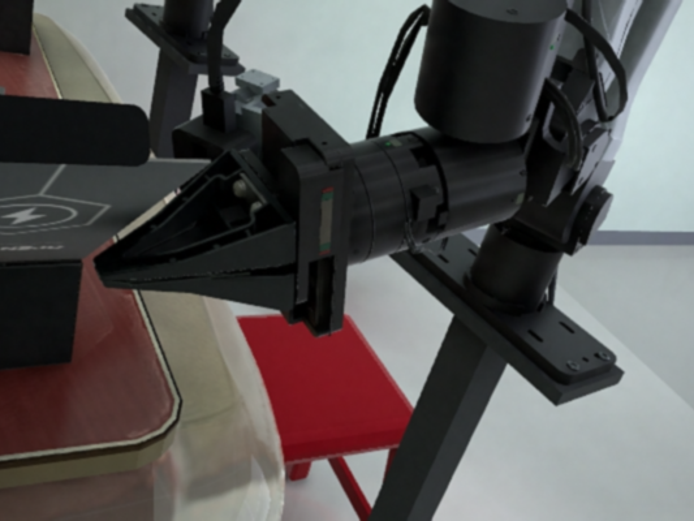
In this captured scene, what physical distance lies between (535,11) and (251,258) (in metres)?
0.156

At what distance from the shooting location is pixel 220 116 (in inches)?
14.99

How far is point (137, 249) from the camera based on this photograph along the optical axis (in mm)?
319

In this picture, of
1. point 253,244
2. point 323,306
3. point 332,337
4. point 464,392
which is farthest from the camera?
point 332,337

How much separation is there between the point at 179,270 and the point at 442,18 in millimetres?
152

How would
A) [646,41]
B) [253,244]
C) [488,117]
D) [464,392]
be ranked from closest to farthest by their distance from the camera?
[253,244]
[488,117]
[646,41]
[464,392]

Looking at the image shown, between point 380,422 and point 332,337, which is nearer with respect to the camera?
point 380,422

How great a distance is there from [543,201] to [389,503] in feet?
1.400

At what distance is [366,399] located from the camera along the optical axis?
105.6cm

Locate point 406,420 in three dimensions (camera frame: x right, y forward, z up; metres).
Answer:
(0.084, 1.044, -0.223)

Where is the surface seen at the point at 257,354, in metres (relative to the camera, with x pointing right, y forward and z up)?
(-0.129, 1.073, -0.136)

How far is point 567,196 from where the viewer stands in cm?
51.3

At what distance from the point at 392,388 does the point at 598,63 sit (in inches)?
29.84

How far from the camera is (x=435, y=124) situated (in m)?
0.340

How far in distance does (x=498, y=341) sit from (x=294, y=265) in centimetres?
29.4

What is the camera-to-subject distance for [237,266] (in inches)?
12.25

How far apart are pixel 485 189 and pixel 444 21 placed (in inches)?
3.36

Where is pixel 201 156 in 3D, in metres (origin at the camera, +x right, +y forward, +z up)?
(-0.082, 0.421, 0.058)

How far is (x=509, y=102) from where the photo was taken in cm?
32.5

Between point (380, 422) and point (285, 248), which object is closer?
point (285, 248)

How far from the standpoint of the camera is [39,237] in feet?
1.094

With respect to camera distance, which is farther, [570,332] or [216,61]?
[570,332]

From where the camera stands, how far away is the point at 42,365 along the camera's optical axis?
424 millimetres
